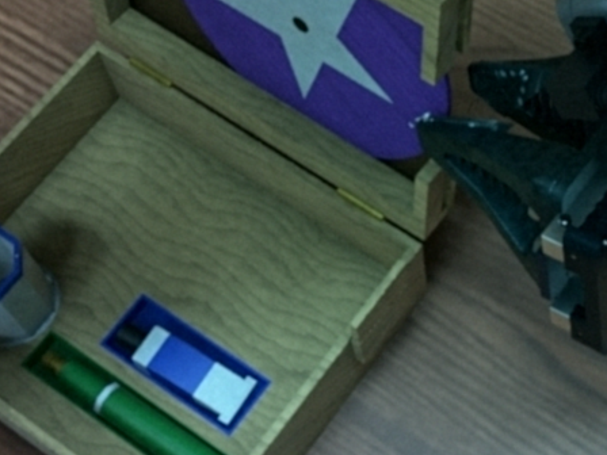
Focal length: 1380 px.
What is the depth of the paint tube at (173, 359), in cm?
61.8
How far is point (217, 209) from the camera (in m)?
0.630
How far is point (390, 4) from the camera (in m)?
0.466
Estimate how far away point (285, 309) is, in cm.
60.8
